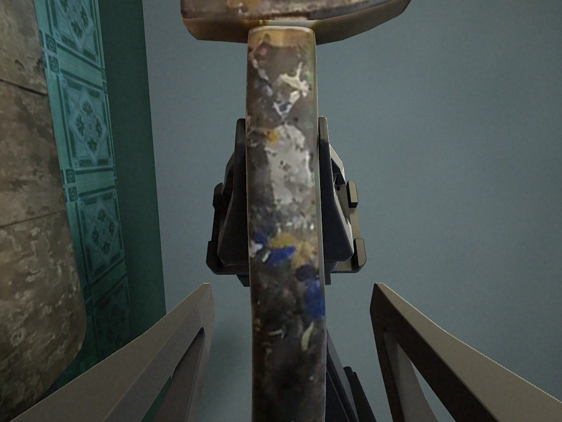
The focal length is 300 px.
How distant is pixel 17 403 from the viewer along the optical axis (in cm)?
20.5

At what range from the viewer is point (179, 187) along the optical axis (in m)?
1.615

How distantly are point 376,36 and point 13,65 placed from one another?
71.85 inches

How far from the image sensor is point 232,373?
1727mm

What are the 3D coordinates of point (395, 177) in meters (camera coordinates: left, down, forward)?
(-0.662, -0.194, 1.735)

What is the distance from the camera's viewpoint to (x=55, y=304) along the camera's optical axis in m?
0.250

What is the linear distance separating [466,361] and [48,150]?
30.9 centimetres

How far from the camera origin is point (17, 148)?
0.711ft

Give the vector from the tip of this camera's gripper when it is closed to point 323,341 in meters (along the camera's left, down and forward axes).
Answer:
(-0.014, 0.023, 0.015)

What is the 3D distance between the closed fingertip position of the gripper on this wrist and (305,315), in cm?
1.7

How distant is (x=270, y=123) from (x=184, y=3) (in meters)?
0.058

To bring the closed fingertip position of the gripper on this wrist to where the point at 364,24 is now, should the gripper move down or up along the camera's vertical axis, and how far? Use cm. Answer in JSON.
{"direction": "up", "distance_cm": 11.1}

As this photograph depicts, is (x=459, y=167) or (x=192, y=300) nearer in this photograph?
(x=192, y=300)

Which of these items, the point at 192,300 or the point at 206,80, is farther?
the point at 206,80

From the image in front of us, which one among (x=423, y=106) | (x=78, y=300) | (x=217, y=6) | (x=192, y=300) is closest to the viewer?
(x=192, y=300)

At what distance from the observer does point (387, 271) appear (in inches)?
69.91

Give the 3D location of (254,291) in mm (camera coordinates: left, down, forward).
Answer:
(11, 33, 124)

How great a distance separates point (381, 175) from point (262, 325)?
1.724 m

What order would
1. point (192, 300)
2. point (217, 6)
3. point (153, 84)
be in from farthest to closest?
point (153, 84) → point (217, 6) → point (192, 300)

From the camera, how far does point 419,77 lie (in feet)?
5.586

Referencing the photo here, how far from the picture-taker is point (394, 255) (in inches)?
69.77

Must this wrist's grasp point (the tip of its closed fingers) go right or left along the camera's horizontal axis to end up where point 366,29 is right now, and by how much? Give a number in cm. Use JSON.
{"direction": "right", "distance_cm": 3.4}

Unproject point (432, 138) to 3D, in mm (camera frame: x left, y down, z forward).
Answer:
(-872, -420, 1739)

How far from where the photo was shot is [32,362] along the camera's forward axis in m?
0.220

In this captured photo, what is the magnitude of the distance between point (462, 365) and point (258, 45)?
124mm

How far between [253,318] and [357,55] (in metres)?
1.827

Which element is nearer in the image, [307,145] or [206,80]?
[307,145]
